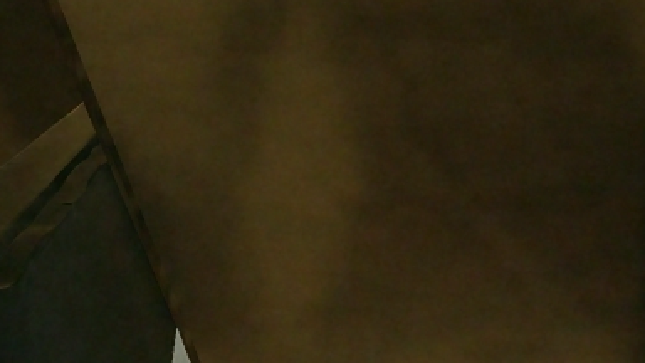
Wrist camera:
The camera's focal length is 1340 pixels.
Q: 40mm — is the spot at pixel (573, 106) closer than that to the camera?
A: no
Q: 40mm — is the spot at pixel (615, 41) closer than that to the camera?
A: no
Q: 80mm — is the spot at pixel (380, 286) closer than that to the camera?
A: no
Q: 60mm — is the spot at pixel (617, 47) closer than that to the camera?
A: no
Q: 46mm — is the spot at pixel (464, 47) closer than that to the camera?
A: no
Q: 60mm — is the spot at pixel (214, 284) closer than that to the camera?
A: no
